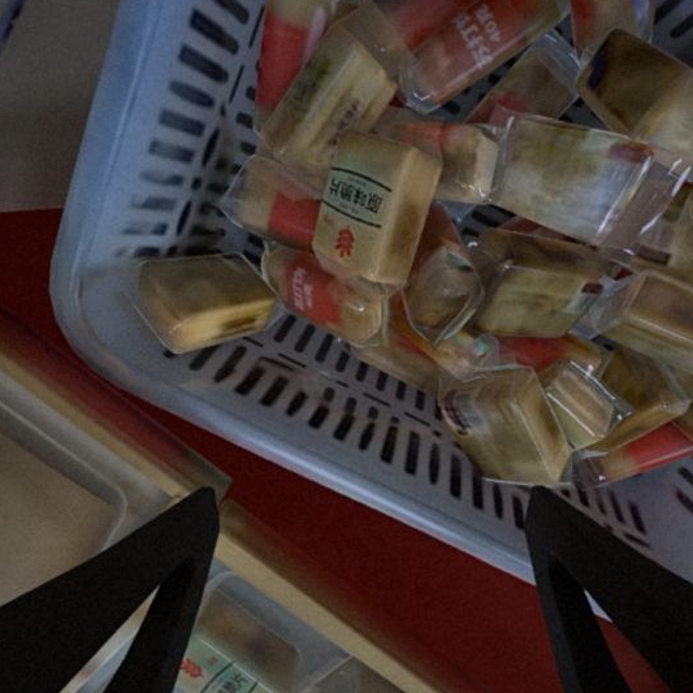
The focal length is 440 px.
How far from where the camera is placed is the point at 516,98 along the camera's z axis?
23.5 cm

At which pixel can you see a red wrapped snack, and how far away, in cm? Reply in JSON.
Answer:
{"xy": [512, 29], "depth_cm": 21.8}

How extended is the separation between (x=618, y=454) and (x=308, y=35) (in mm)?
317

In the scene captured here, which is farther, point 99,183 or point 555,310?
point 555,310

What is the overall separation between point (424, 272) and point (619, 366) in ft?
0.482

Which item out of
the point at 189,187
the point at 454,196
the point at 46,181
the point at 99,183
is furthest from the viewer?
the point at 46,181

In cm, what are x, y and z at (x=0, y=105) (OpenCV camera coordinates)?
(-15.9, -11.2, 21.1)

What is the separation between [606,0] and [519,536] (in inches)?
10.86

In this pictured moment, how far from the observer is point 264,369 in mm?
268

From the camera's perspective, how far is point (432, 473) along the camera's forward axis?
0.838 feet

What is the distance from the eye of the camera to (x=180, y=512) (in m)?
0.095

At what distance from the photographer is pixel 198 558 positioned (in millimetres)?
102

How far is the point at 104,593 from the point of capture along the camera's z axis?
7.0cm

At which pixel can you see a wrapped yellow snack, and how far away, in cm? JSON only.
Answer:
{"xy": [300, 169], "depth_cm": 23.4}

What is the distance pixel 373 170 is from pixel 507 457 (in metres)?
0.170

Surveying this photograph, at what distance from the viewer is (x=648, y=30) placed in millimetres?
211

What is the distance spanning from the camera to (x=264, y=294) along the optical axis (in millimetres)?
273

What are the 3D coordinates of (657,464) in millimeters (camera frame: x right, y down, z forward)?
(210, 80, 289)

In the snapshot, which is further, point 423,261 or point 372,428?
point 372,428
